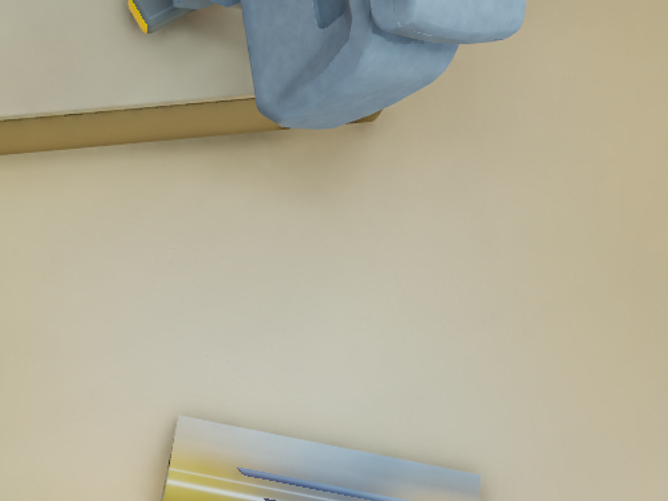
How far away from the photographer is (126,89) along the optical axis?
80.5 centimetres

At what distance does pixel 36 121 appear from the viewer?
32.03 inches

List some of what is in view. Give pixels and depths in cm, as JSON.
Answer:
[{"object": "brown box", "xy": [28, 141], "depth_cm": 85.4}]

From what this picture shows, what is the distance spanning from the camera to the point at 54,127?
0.832 meters

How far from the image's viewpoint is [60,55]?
0.804m

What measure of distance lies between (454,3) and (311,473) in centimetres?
28.6

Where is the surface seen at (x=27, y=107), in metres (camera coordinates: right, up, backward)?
(-0.132, 0.061, -0.799)

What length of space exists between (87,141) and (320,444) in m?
0.179

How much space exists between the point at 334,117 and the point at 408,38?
0.051 metres

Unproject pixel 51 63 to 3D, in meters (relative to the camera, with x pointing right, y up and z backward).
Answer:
(-0.122, 0.081, -0.803)

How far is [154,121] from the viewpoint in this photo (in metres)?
0.842

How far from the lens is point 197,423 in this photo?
869 millimetres

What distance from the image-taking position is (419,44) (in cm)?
67.8

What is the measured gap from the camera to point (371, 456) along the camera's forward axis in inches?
34.53
